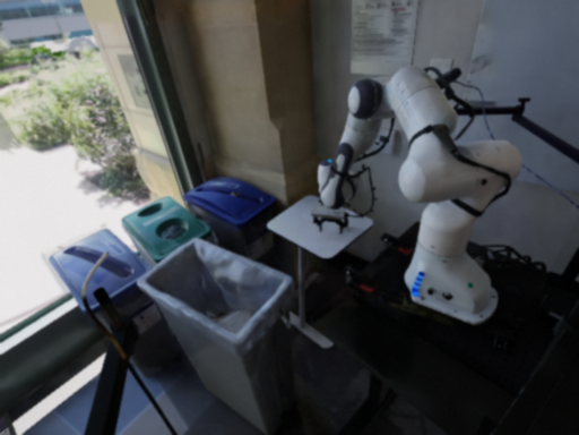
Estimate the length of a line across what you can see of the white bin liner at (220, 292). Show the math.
Real size ≈ 29.4 cm
Edge pixels: (196, 329), (245, 257)
Size in the image = √((245 − 196)² + (329 − 257)²) = 87 px
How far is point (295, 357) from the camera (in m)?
1.635
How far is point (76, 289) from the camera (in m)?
1.287
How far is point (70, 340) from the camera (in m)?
1.674
